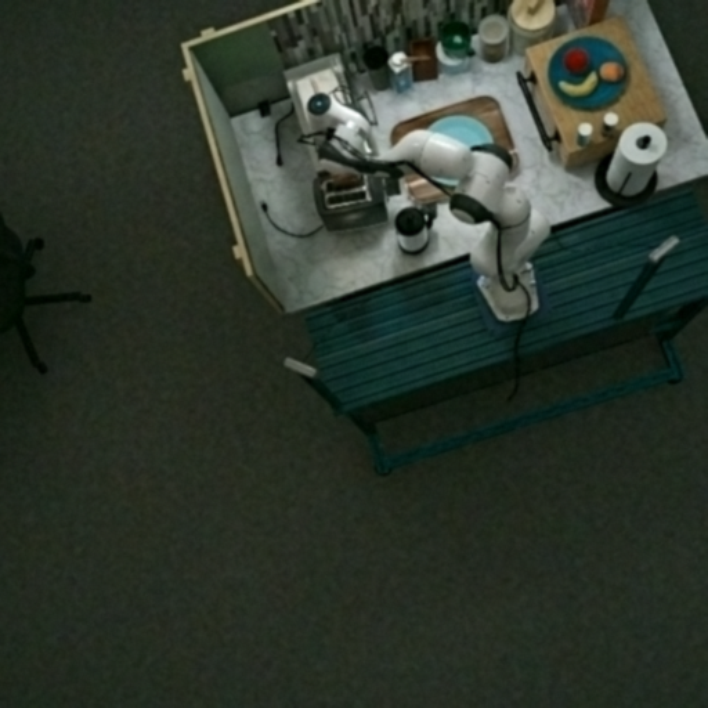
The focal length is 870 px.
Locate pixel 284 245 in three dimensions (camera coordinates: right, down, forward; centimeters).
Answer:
(-24.1, -37.4, 300.9)

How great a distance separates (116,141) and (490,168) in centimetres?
247.9

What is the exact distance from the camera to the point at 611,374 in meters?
3.630

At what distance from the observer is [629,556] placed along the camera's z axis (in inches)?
136.89

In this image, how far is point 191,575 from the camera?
368.2cm

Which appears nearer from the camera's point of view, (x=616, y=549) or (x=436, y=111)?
(x=436, y=111)

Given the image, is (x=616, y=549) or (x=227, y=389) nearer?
(x=616, y=549)

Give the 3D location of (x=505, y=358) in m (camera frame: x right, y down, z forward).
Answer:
(0.493, 0.016, 2.844)

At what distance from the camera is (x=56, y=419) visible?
3899 mm

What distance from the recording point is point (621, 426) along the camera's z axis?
358.2 cm

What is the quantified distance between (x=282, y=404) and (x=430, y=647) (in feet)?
3.851

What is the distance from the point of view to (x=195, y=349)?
3882mm

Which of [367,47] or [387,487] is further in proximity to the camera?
[387,487]

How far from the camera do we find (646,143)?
257.9cm

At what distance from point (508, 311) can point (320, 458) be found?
4.104ft

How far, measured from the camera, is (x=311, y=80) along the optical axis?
9.427 ft

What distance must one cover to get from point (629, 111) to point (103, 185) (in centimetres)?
243.8
